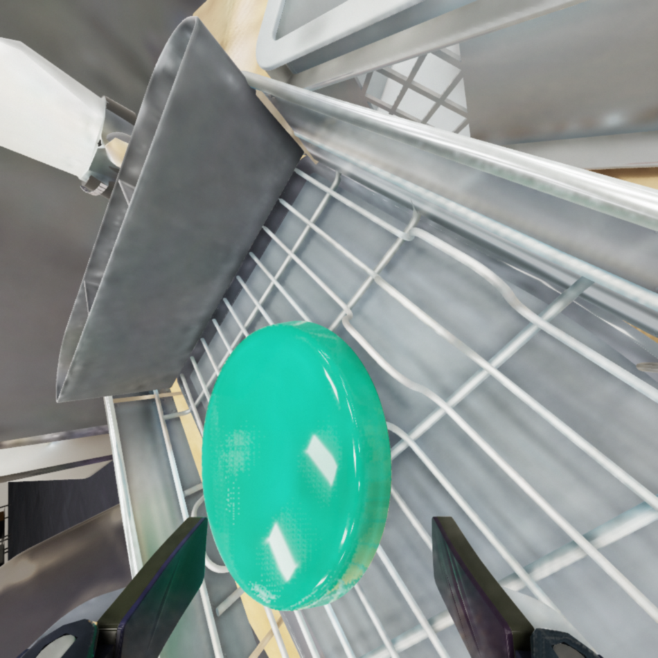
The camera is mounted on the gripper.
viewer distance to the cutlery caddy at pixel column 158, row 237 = 176 mm
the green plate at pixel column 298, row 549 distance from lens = 124 mm
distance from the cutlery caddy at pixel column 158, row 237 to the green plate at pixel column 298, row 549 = 220 mm
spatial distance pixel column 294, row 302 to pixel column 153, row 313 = 128 mm
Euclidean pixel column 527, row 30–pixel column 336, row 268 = 151 mm
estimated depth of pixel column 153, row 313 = 212 mm
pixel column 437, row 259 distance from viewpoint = 163 mm
